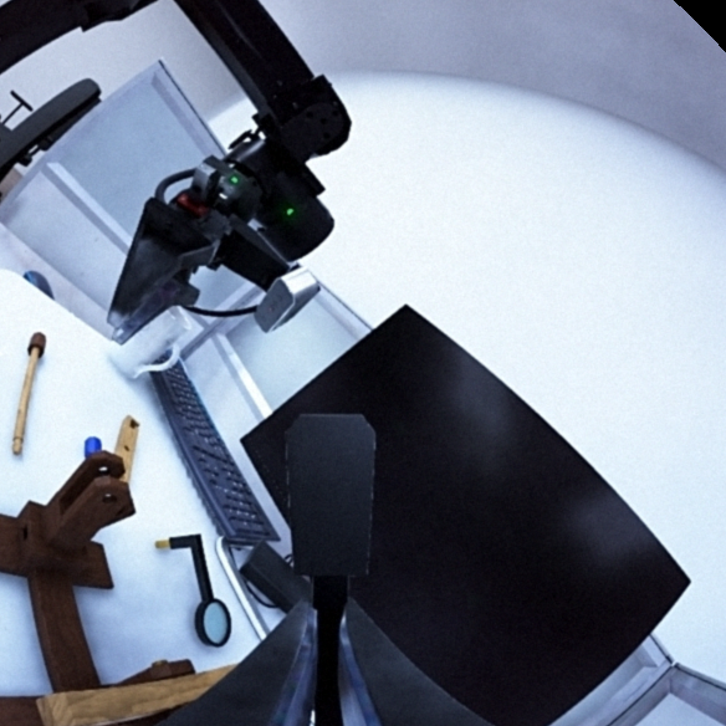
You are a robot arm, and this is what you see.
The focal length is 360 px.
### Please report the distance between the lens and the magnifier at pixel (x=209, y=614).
24 centimeters.

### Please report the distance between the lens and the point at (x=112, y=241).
61 centimeters.

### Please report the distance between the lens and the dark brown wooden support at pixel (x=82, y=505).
14 centimeters.

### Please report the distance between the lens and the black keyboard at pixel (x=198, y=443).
49 centimeters.

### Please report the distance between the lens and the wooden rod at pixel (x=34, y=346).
27 centimeters.

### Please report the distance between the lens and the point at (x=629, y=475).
52 centimeters.

